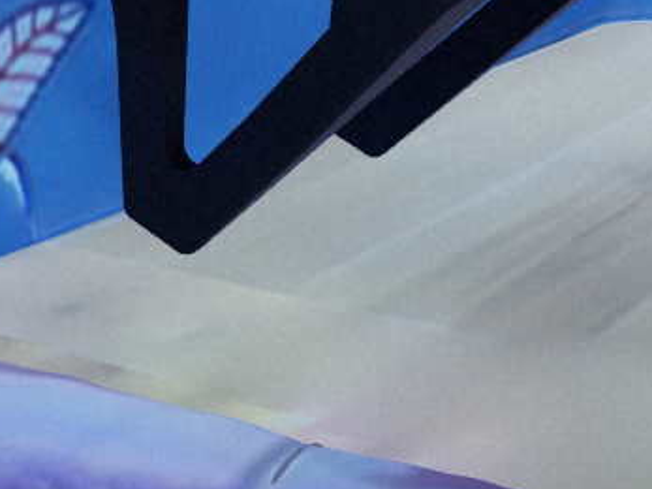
At what distance from the camera does pixel [645, 476] appear? Tell me briefly.
Maybe 39.3cm.
What is the distance between pixel [519, 170] and pixel [230, 269], measured point to point? Tell me briefly.
Around 16.7cm, point to point.
For this image, determine the depth of pixel [472, 307]. Answer in a sentence.
The camera is 50.1cm from pixel [472, 307].
